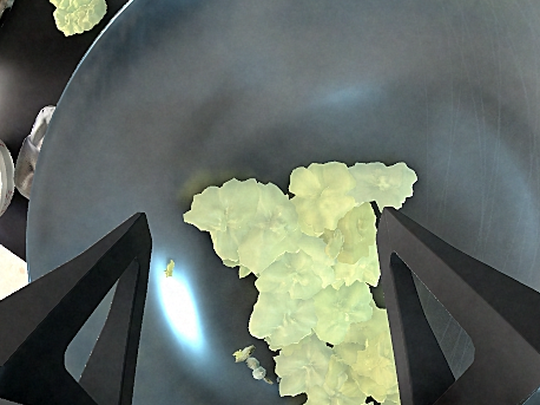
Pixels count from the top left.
Input: Distance from the jaw tips to the spot at (x=294, y=330) along the approach axis?
Output: Close to 1.3 inches.
Input: Distance from the jaw tips to the spot at (x=211, y=324) along the approach axis?
Output: Close to 1.6 inches.
Input: Distance from the jaw tips to the spot at (x=217, y=360) along the approach axis?
Output: Close to 0.9 inches.
Input: Say whether the arm needs to shift left or right to align with the spot at (x=211, y=324).
Output: Confirmed: left.
Input: The spot at (x=294, y=330), left or right of the fingertips, and how much?
Output: 0.7 inches to the right, more or less.
